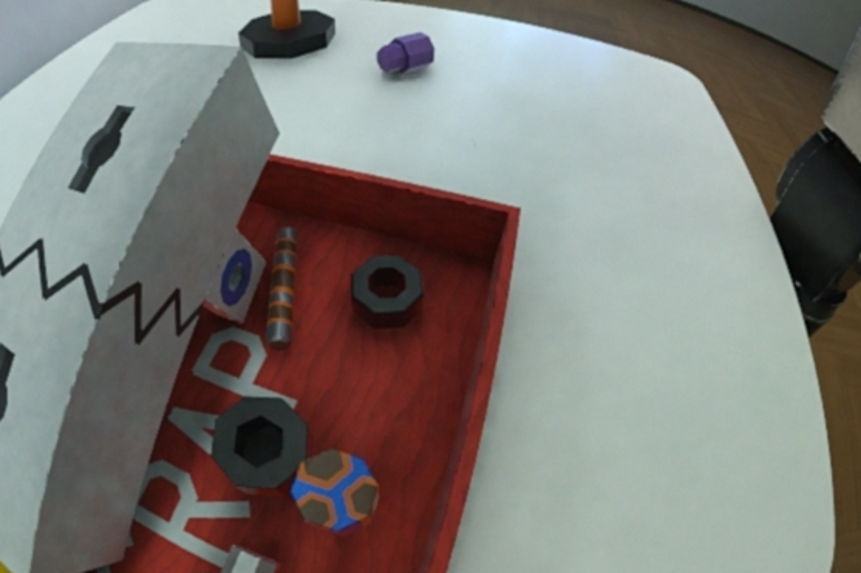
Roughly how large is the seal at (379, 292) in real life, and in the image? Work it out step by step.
Physical size ≈ 2.4 cm
Endpoints: (350, 292), (423, 292)
Size in the image = 423 − 350 = 73 px
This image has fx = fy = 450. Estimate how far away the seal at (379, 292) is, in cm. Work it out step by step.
Distance from the camera = focal length × physical size / size in the image = 450 × 2.4 / 73 = 14.8 cm
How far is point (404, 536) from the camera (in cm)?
10.2
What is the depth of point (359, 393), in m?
0.132
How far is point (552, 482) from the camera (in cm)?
11.7
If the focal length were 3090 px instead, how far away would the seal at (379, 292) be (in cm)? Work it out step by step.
Distance from the camera = focal length × physical size / size in the image = 3090 × 2.4 / 73 = 101.6 cm
